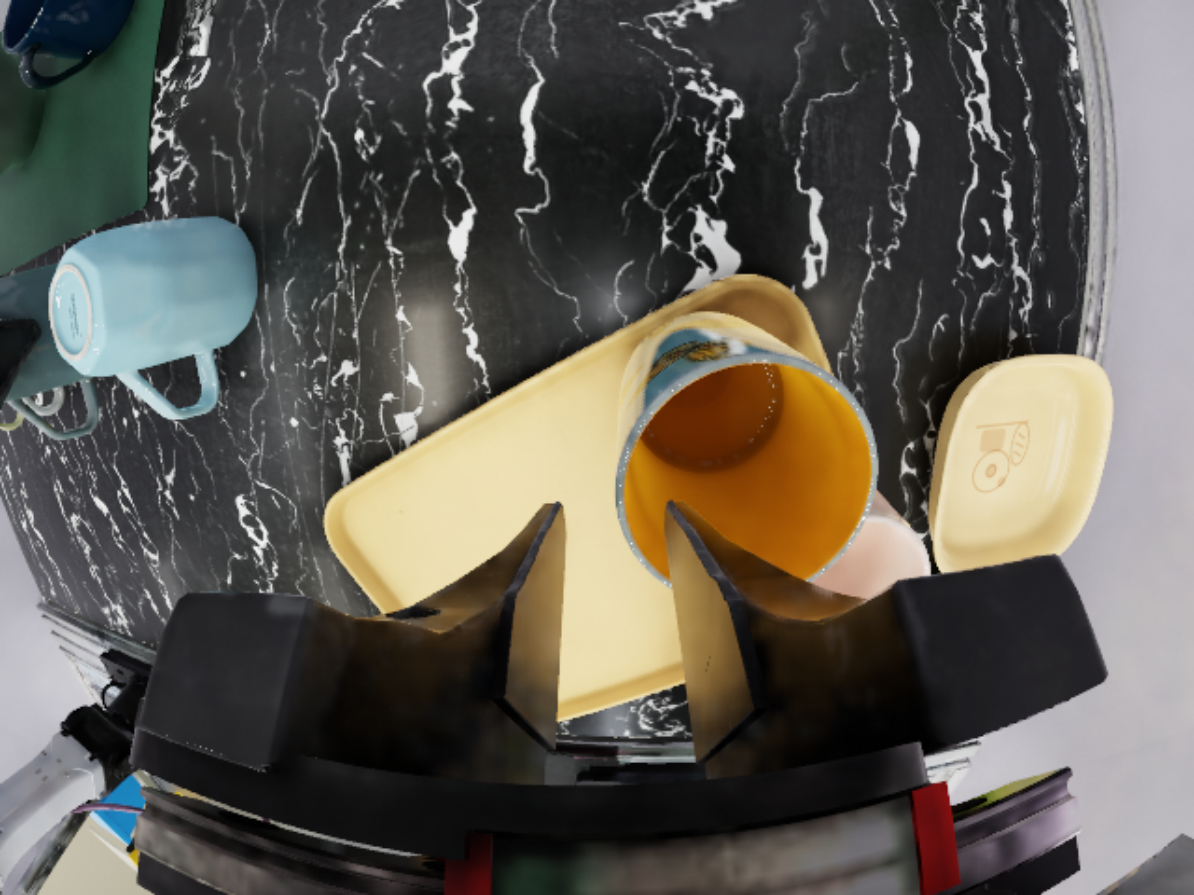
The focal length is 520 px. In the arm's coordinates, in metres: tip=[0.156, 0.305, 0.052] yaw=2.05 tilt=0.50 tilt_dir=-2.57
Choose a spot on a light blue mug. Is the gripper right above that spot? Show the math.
Light blue mug: pixel (142, 319)
Where the gripper would land: (616, 454)
Error right in the image ~ -0.217 m
Error up in the image ~ 0.069 m
Image right, in the arm's axes = (cos(yaw), sin(yaw)) = (cos(2.05), sin(2.05)) = (-0.461, 0.887)
Image up, in the arm's axes = (-sin(yaw), cos(yaw)) = (-0.887, -0.461)
Move = error right * image right + error up * image up = -0.217 * (-0.461, 0.887) + 0.069 * (-0.887, -0.461) = (0.039, -0.224) m
Goal = tip + move = (0.156, 0.305) + (0.039, -0.224) = (0.195, 0.081) m
Distance to move = sqrt(0.039**2 + (-0.224)**2) = 0.227 m
Lined up (within 0.02 m)? 0.227 >= 0.02, so no
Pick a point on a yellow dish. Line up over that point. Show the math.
Yellow dish: pixel (991, 483)
Where the gripper would land: (616, 454)
Error right in the image ~ 0.239 m
Error up in the image ~ -0.067 m
Image right, in the arm's axes = (cos(yaw), sin(yaw)) = (cos(2.05), sin(2.05)) = (-0.461, 0.887)
Image up, in the arm's axes = (-sin(yaw), cos(yaw)) = (-0.887, -0.461)
Move = error right * image right + error up * image up = 0.239 * (-0.461, 0.887) + (-0.067) * (-0.887, -0.461) = (-0.051, 0.243) m
Goal = tip + move = (0.156, 0.305) + (-0.051, 0.243) = (0.105, 0.548) m
Distance to move = sqrt((-0.051)**2 + 0.243**2) = 0.248 m
Lined up before the move (within 0.02 m)? 0.248 >= 0.02, so no
